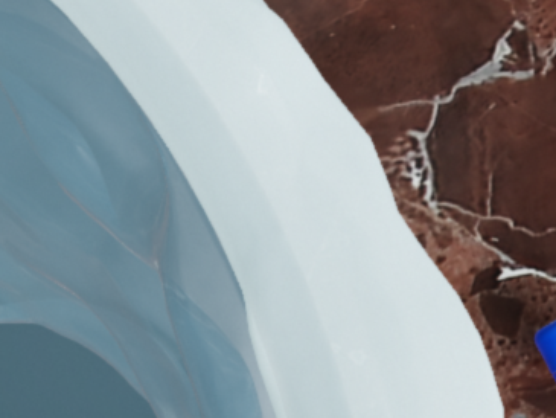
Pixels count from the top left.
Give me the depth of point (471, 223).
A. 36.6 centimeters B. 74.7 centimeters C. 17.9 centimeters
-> A
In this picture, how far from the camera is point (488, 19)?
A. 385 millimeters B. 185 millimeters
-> A
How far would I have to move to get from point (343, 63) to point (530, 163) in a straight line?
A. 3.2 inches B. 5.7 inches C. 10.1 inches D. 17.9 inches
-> A
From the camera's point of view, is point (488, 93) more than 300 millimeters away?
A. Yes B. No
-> A
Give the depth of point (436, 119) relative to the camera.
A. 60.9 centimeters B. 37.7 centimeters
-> B
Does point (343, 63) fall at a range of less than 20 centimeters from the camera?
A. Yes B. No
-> B
